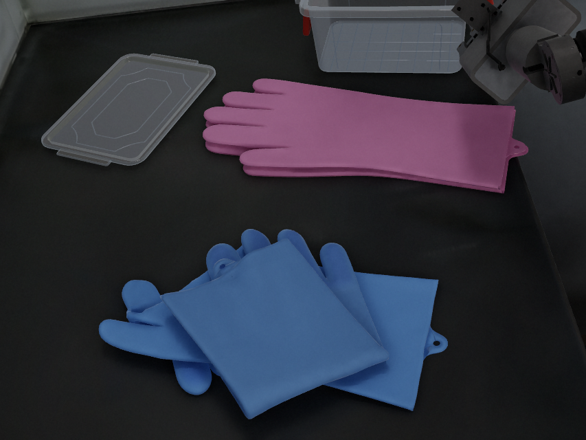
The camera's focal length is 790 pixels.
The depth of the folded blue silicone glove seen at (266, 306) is 642 mm.
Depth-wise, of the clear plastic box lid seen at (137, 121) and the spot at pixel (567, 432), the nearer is the spot at pixel (567, 432).
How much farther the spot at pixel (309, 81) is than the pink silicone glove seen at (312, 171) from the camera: 125 mm.
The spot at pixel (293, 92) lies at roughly 889 mm from the camera.
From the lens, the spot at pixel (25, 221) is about 806 mm away.
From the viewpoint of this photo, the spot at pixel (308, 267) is 674 mm away.
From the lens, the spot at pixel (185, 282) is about 721 mm away.
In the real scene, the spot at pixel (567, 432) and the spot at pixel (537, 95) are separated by 751 mm, point to point.
